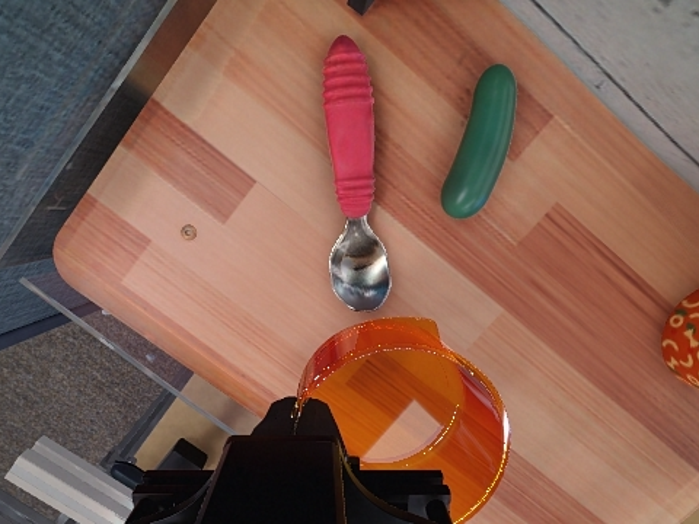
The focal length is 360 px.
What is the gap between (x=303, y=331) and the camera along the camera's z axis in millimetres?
198

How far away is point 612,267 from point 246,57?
0.718ft

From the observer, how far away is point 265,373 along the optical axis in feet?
0.66

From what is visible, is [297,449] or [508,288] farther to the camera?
[508,288]

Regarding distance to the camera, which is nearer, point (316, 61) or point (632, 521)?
point (316, 61)

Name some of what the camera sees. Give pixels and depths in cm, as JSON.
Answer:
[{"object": "spoon", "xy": [350, 127], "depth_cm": 16.2}, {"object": "green cucumber", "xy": [490, 144], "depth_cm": 16.7}]

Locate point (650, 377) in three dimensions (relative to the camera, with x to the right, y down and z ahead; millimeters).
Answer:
(169, 66, 219)

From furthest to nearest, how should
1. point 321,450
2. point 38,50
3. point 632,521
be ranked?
1. point 632,521
2. point 38,50
3. point 321,450

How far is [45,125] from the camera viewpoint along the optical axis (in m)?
0.17

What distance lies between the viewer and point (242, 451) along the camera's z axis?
0.267 ft

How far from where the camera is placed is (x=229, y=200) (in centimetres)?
18.2

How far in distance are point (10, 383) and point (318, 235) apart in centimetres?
93.6

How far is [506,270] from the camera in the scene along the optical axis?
201mm

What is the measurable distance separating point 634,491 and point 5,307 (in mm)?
420

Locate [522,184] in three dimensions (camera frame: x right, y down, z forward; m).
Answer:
(0.087, -0.040, 0.193)

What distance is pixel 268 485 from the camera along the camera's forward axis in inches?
2.84

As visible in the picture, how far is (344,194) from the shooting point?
6.64 inches

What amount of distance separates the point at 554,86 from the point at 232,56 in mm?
159
